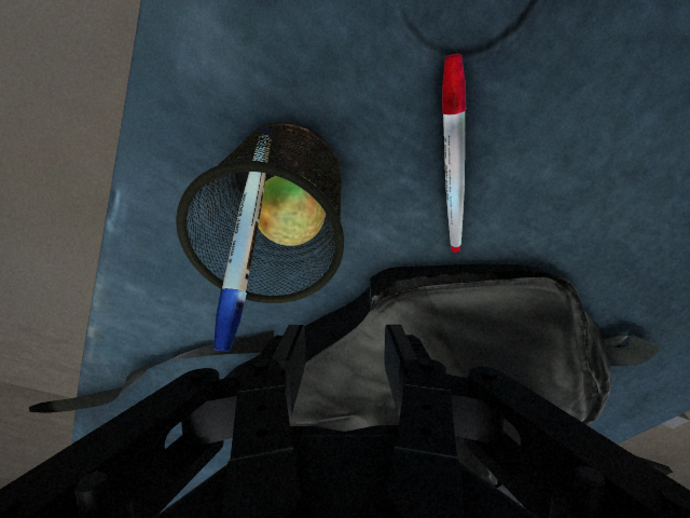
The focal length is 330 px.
The distance separating the black mesh pen cup located at (x=315, y=163) and the white marker located at (x=454, y=214) is roughly 123mm.
The estimated depth of the white marker located at (x=454, y=214) from the camera is 259mm.
The real-world distance between the spot at pixel (x=438, y=254) and the spot at pixel (x=609, y=385) is approximately 255mm.
Between the black mesh pen cup located at (x=315, y=163) and the spot at pixel (x=609, y=385), the one that comes first in depth is the black mesh pen cup located at (x=315, y=163).
Judging by eye, the spot at pixel (x=547, y=4) is 192mm from the camera.
Measured from the camera, the spot at pixel (x=409, y=103) is 225mm away.
The image puts the spot at pixel (x=620, y=427) at a depth of 459mm.
